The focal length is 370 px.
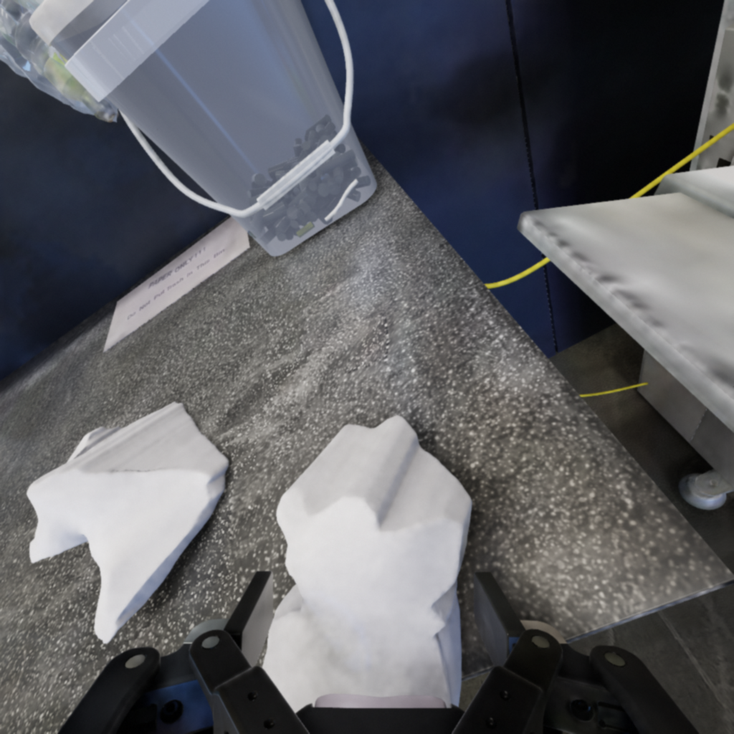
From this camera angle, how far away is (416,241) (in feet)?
1.090

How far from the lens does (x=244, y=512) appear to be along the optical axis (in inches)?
10.26

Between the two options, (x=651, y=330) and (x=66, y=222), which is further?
(x=66, y=222)

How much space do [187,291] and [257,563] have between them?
39.8cm

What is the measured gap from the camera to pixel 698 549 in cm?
14.6

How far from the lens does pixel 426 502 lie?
14.6 centimetres

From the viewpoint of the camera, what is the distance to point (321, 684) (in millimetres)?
141

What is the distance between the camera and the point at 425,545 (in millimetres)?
132

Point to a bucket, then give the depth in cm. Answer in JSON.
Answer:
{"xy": [204, 81], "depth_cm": 29.2}

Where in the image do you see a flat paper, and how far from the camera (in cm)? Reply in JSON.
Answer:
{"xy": [170, 282], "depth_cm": 55.3}

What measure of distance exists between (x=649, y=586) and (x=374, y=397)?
0.560 ft

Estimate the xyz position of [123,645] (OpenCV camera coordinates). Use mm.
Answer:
(-166, 190, 249)

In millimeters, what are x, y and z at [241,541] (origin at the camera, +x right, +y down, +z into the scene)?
(-86, 119, 249)

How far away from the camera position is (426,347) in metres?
0.263

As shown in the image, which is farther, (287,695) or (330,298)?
(330,298)

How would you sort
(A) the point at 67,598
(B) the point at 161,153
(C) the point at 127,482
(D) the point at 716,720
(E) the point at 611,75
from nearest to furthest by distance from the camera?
1. (C) the point at 127,482
2. (A) the point at 67,598
3. (B) the point at 161,153
4. (E) the point at 611,75
5. (D) the point at 716,720

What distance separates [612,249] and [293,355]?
0.244 m

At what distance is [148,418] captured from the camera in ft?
1.100

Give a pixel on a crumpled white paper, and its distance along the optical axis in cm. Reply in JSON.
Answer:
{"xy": [157, 502], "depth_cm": 26.3}

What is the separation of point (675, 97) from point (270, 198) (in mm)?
773
